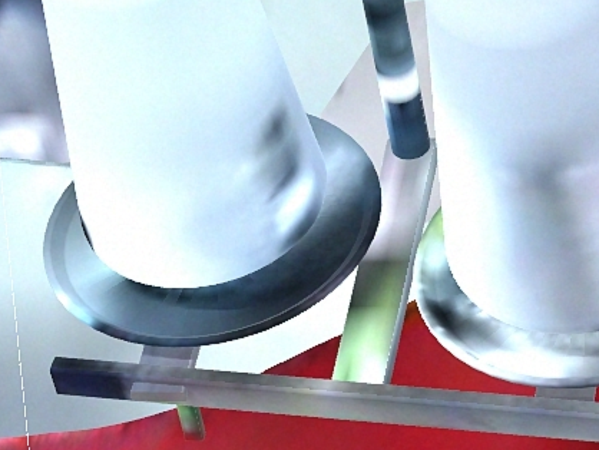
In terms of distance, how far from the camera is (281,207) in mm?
1217

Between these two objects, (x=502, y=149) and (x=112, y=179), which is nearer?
(x=502, y=149)

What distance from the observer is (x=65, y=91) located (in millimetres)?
1194

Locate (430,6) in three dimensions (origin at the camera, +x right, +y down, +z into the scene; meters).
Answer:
(0.046, -0.076, 1.117)

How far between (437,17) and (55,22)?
0.149 m

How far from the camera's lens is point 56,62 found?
119.0 cm

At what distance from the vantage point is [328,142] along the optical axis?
129.1cm

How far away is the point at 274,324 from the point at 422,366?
110 millimetres

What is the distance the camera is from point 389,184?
4.204 feet

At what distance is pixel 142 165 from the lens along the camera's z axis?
3.904ft

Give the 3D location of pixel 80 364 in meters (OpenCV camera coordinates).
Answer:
(-0.084, 0.054, 1.229)

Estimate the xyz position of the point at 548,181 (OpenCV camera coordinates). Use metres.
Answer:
(0.088, -0.015, 1.128)

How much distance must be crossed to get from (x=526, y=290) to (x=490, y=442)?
0.171 metres

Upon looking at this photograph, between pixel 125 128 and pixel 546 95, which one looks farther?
pixel 125 128

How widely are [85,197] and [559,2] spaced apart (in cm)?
22.5

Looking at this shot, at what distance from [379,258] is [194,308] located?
7.6cm

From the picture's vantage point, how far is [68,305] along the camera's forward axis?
124.5 cm

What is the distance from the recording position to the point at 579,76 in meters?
1.103

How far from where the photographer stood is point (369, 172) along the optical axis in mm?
1269

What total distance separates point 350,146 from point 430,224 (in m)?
0.058
